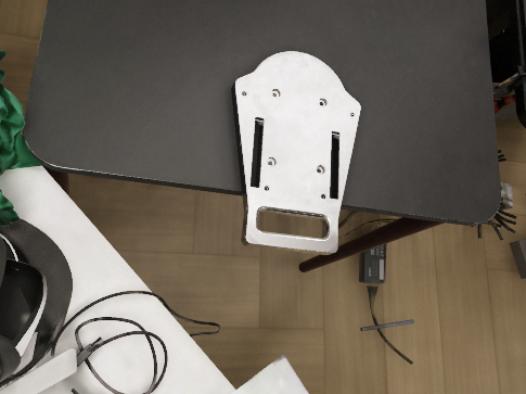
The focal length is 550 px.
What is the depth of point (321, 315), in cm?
150.9
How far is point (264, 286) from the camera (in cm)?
148.1
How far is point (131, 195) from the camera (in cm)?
143.8
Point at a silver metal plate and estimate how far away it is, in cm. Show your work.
Position in the image: (298, 182)
Edge pixels: (236, 145), (351, 157)
Span in pixels = √((351 − 236)² + (157 − 145)²) = 116 px
Real span ≈ 16.3 cm
Depth = focal length × real span / span in pixels = 550 × 16.3 / 116 = 77.3 cm
